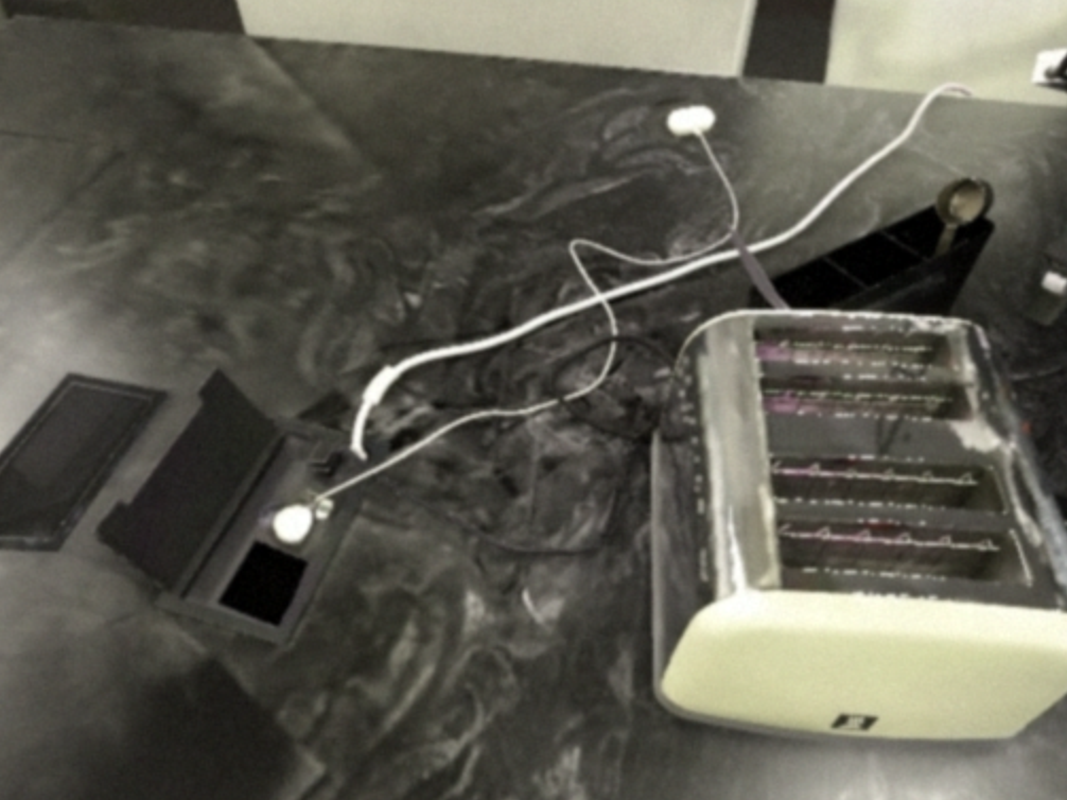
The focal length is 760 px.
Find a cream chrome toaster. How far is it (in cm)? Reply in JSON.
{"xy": [932, 533], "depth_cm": 46.6}
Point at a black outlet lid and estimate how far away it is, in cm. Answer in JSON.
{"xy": [196, 478], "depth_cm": 69.1}
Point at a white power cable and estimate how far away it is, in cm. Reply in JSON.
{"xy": [376, 387], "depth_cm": 74.6}
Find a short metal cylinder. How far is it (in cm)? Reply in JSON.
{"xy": [951, 198], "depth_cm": 74.2}
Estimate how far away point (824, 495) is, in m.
0.528
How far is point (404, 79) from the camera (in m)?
1.186
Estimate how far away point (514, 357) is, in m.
0.812
